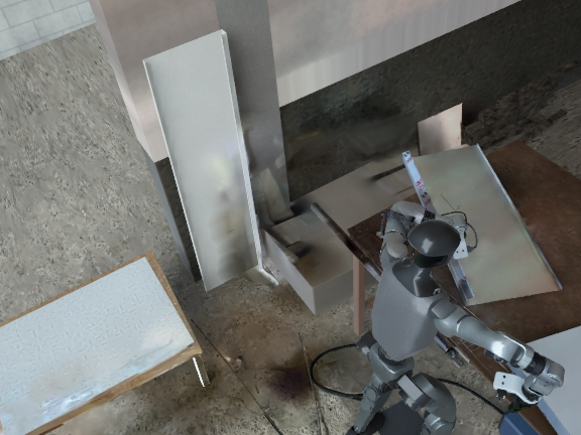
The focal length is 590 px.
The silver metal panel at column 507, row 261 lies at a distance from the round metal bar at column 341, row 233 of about 0.62 m.
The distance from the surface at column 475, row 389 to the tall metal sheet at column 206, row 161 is 1.56 m.
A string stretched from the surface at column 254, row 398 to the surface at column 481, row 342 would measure 1.44 m.
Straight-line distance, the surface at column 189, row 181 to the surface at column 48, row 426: 1.17 m.
